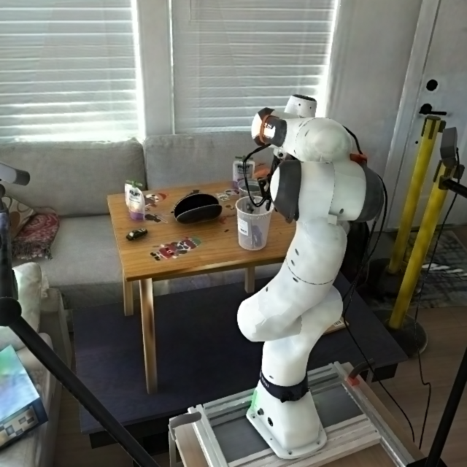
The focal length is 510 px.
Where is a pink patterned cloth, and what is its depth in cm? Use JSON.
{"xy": [47, 230], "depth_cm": 253.6}
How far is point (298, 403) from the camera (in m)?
1.26
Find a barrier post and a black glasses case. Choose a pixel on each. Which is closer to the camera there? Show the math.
Barrier post: pixel (387, 276), depth ≈ 296.5 cm
Black glasses case: pixel (205, 211), depth ≈ 168.5 cm
Depths: 168.5 < 296.5
Closer to the camera: black glasses case
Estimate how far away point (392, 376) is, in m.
2.04
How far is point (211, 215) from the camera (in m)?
1.70
